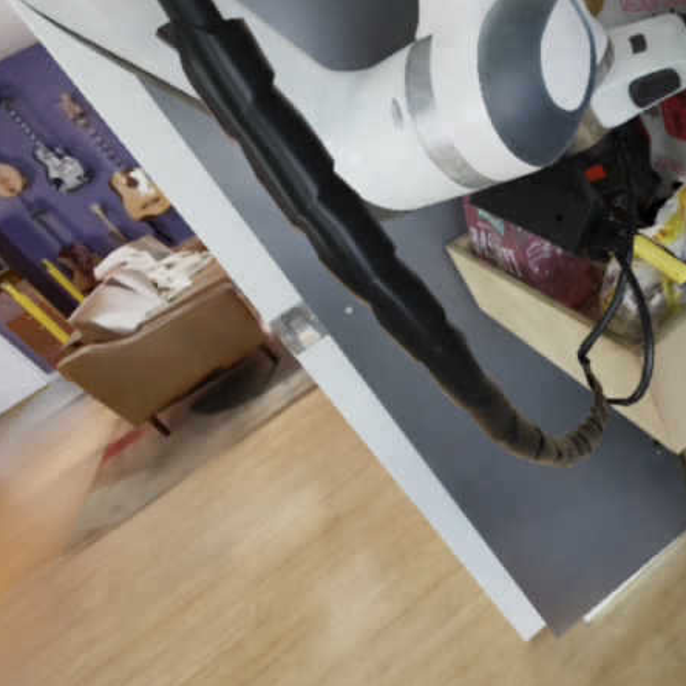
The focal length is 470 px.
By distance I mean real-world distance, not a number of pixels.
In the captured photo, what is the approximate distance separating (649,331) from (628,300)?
11.1 centimetres

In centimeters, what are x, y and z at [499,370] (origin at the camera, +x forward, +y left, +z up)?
(69.4, -24.4, -3.9)

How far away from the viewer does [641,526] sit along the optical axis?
36.00 inches

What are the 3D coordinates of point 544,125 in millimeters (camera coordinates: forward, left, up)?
(206, -101, 107)

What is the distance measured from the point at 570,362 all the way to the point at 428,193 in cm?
23.7

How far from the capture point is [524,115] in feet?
0.66

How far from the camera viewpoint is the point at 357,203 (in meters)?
0.07

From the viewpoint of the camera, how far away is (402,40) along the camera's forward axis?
0.48m

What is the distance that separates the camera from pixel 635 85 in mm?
257

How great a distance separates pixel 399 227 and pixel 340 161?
0.30m

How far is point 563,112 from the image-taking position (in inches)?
8.04

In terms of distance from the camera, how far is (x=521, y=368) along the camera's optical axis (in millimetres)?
699

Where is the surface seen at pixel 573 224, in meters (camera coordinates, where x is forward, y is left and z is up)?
(0.284, -0.156, 0.078)

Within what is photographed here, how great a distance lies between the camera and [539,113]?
202 mm

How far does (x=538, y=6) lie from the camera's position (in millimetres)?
193

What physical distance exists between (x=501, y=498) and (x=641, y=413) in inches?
20.09

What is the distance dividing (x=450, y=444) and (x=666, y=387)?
458 millimetres
